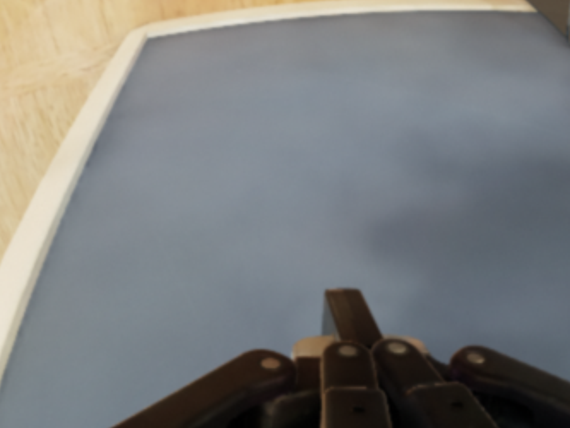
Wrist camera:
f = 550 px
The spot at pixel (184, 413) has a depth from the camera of 96 millimetres.
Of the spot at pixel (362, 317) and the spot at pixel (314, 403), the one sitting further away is the spot at pixel (362, 317).
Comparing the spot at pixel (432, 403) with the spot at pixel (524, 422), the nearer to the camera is the spot at pixel (432, 403).
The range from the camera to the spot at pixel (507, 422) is 118 millimetres.
